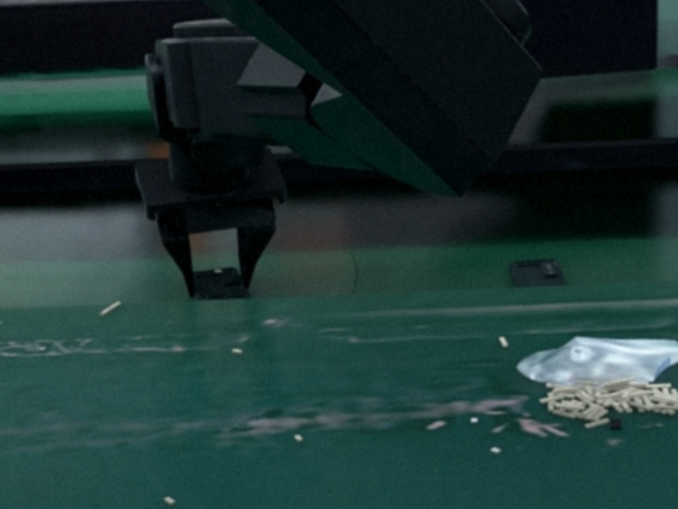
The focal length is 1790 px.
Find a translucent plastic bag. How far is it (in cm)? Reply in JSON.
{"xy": [595, 360], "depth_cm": 118.3}
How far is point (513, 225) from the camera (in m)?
1.494
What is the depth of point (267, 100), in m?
1.061
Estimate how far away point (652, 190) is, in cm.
156.5
